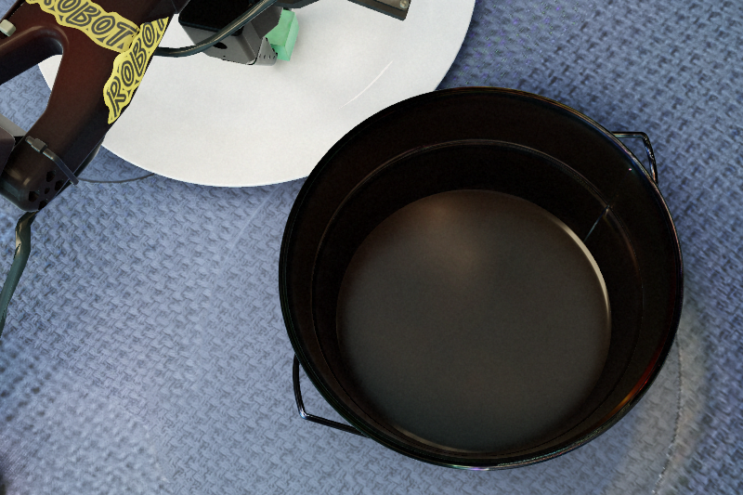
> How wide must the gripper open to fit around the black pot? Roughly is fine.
It's about 17cm across.
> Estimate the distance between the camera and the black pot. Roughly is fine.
61cm or so.
